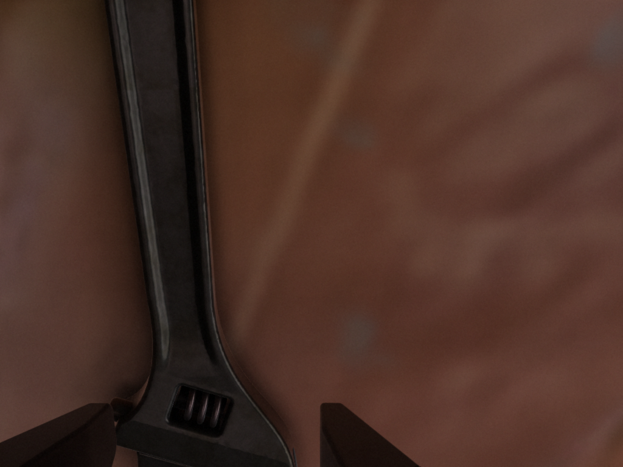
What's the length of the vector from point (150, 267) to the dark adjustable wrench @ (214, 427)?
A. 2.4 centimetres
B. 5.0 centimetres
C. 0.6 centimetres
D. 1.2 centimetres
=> B
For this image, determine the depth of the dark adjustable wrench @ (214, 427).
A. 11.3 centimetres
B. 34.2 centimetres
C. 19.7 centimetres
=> C
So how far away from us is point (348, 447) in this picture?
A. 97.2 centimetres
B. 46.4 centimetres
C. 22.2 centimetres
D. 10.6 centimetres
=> D
